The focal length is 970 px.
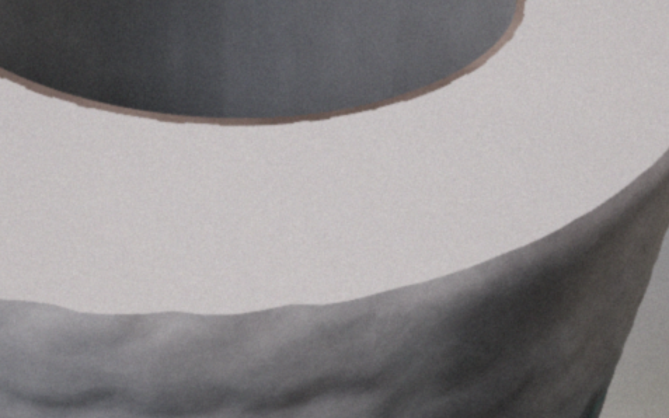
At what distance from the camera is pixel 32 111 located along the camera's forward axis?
60 mm

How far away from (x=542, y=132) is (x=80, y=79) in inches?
2.45

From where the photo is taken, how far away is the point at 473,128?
0.06 m

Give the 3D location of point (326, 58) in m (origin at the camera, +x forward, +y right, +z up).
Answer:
(0.113, -0.001, 0.017)

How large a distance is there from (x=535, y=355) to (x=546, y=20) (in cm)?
2.8

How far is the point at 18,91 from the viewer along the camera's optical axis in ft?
0.20

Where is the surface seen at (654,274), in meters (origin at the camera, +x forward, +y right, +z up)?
(0.610, 0.195, -0.040)

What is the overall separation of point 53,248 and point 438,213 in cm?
2.2

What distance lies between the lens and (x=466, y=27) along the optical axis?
0.310 ft

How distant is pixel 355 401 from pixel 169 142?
0.02 metres

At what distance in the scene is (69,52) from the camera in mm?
105

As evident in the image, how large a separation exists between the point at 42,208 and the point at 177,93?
0.07 meters

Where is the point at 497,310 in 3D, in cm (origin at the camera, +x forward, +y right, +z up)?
(5.6, 0.9, -0.6)

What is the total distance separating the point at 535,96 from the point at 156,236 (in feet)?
0.09

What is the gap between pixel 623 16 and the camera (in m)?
0.08

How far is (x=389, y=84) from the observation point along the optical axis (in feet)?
0.36

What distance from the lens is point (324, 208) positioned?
2.20 inches

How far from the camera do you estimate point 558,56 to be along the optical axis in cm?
7.1
